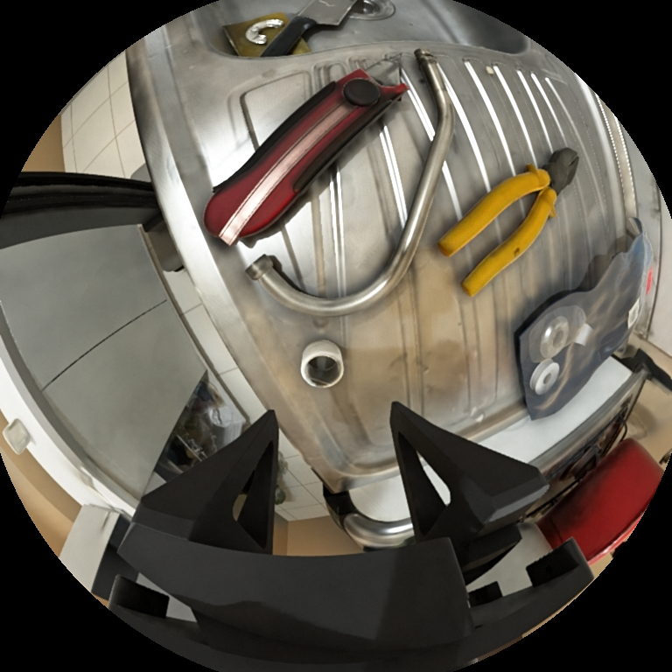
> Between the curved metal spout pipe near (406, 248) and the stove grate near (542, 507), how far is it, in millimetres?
About 527 millimetres.
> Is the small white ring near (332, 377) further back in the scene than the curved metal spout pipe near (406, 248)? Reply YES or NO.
YES
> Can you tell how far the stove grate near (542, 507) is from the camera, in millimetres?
That's 263 millimetres.
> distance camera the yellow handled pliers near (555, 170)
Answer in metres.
About 0.116 metres.
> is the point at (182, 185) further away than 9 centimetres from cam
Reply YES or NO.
YES
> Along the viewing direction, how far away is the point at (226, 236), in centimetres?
The depth is 12.8 centimetres.
